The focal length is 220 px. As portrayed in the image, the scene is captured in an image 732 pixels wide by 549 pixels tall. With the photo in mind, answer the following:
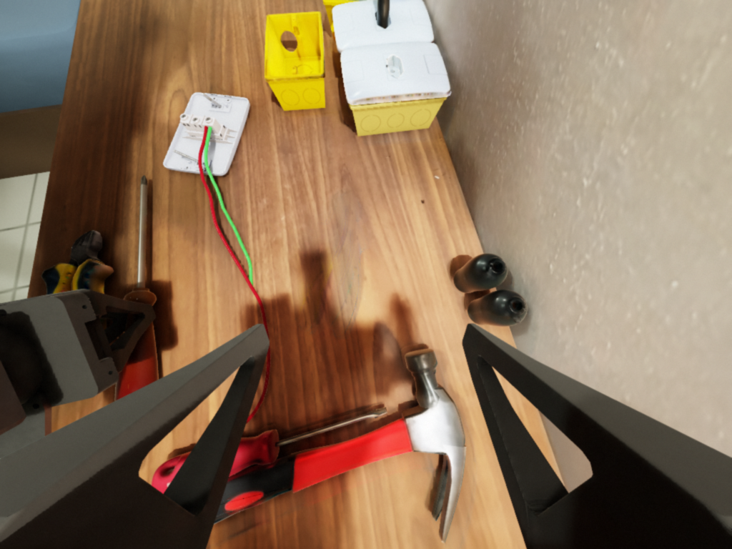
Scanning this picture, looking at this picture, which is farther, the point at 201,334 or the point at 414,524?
the point at 201,334

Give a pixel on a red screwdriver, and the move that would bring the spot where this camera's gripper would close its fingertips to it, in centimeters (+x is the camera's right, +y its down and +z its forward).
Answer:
(249,453), offset (-10.0, 12.4, 7.9)

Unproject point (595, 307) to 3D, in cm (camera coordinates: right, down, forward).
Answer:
(15.3, 2.2, 14.6)

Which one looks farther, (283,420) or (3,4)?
(3,4)

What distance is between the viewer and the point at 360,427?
211 mm

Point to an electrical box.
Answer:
(388, 104)

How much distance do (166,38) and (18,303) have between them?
0.453m

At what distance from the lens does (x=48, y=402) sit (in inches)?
5.21

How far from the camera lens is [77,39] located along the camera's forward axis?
0.340 m

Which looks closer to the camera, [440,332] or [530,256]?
[530,256]

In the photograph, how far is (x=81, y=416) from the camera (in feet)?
0.700

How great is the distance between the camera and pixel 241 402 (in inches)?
3.49

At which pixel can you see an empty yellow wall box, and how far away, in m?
[289, 69], 0.322 m

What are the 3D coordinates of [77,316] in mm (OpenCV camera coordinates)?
(-173, 25, 132)

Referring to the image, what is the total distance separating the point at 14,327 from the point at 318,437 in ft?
0.709

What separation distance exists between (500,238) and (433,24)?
0.282 metres

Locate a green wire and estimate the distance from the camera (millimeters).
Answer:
(243, 249), 248 millimeters

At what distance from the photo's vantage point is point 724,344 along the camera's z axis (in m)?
0.096

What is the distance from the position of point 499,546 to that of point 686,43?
0.346 m

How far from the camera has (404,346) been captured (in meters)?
0.230

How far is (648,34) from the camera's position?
10.1cm
